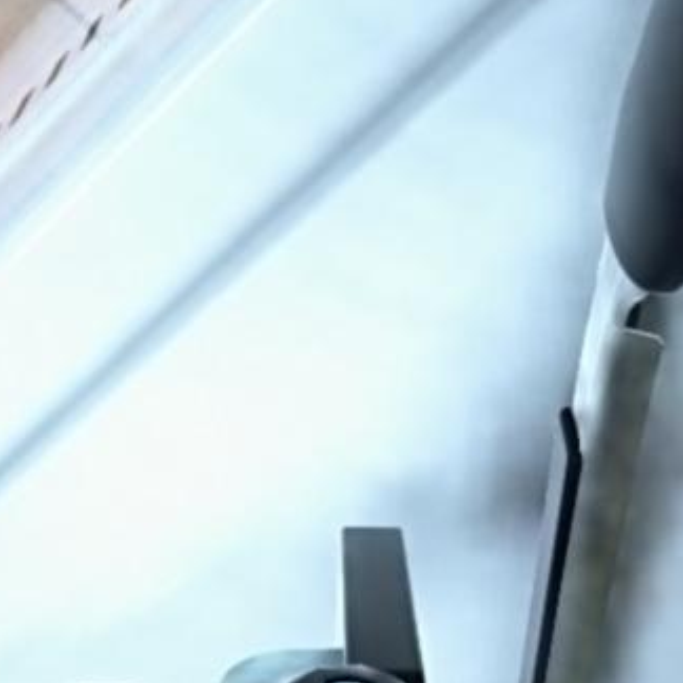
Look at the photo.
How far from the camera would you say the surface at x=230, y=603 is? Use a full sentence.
The surface at x=230, y=603 has a depth from the camera of 8.1 inches.

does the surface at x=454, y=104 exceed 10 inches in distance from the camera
No.

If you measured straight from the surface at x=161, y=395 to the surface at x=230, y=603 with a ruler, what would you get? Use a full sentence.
As the crow flies, the surface at x=161, y=395 to the surface at x=230, y=603 is 1.4 inches.

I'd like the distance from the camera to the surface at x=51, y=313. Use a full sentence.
The z-distance from the camera to the surface at x=51, y=313 is 6.9 inches.

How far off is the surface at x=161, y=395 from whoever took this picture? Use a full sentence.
The surface at x=161, y=395 has a depth from the camera of 7.4 inches.

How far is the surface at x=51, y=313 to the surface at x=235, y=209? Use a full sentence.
The Euclidean distance from the surface at x=51, y=313 to the surface at x=235, y=209 measures 1.1 inches.

